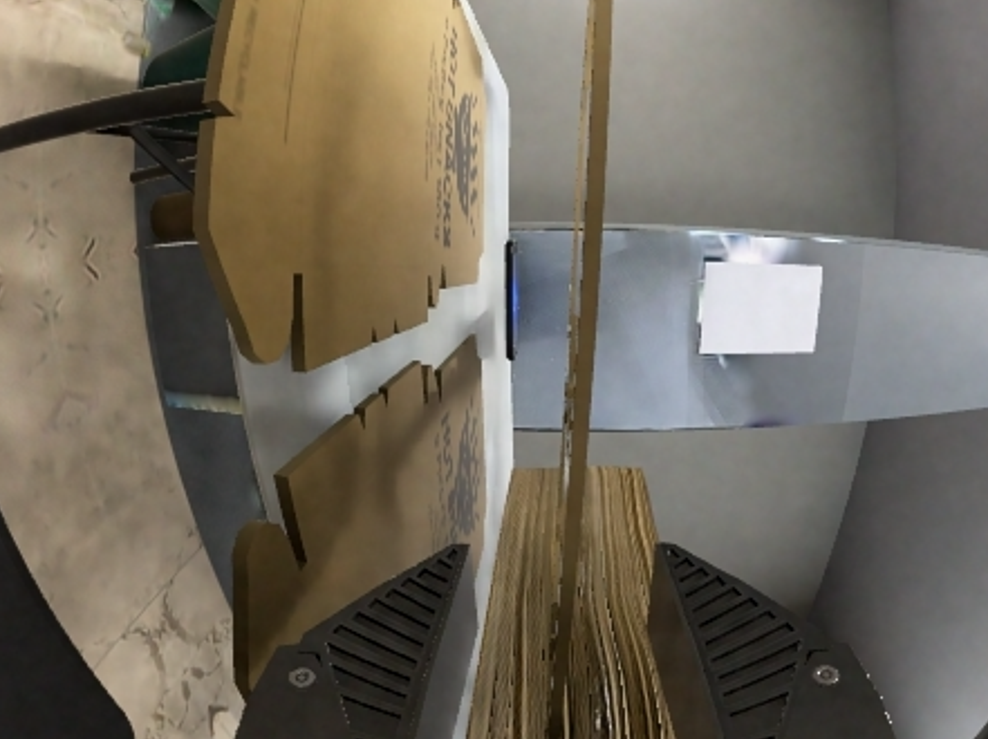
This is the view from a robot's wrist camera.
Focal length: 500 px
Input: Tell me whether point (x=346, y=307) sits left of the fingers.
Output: yes
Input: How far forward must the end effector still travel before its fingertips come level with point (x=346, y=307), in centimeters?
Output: That'd be 5.5 cm.
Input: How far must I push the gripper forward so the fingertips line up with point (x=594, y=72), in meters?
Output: It's 0.025 m.
